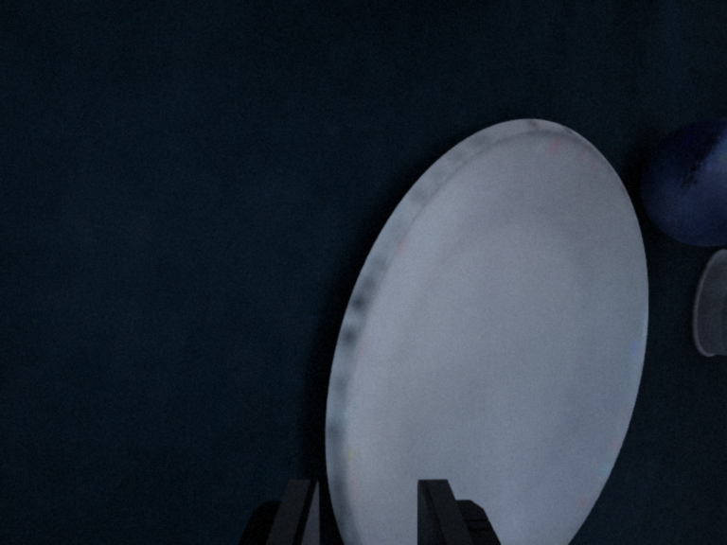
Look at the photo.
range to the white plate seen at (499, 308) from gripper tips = 13.8 centimetres
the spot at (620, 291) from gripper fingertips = 21.4 centimetres
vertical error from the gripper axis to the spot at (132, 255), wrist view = up: 6.3 centimetres
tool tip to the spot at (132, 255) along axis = 2.1 centimetres
